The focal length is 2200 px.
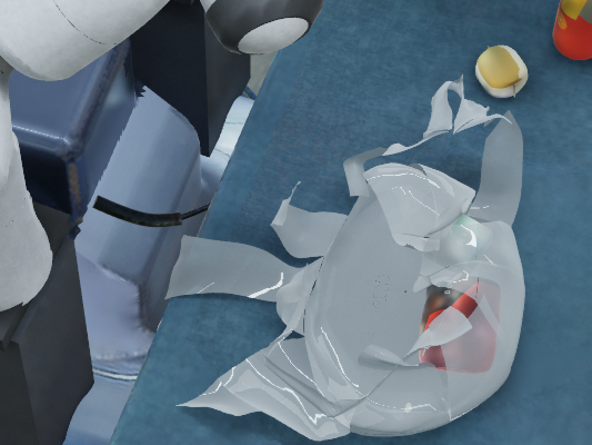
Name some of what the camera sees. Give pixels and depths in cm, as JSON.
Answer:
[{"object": "clear plastic bag", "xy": [320, 378], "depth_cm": 233.9}]

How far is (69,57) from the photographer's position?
2011mm

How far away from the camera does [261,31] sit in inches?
77.40

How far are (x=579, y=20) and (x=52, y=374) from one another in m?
0.729

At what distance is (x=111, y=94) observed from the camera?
100.73 inches

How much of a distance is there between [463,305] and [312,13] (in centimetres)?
47.2

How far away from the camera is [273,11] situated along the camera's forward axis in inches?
76.96

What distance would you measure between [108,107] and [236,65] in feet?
1.185

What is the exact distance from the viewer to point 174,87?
9.217 ft

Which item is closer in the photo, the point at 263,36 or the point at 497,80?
the point at 263,36

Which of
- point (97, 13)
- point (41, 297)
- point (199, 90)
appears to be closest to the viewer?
point (97, 13)

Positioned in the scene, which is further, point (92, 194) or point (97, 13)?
point (92, 194)

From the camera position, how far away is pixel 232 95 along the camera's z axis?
9.596ft

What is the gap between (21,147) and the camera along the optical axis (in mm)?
2491

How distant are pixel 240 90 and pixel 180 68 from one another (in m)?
0.205

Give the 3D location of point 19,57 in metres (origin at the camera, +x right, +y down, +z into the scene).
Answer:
(-0.253, -0.151, 2.014)

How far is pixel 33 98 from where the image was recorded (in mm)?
2505

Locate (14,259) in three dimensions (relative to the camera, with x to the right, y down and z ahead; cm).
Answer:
(-29.7, 3.9, 232.7)
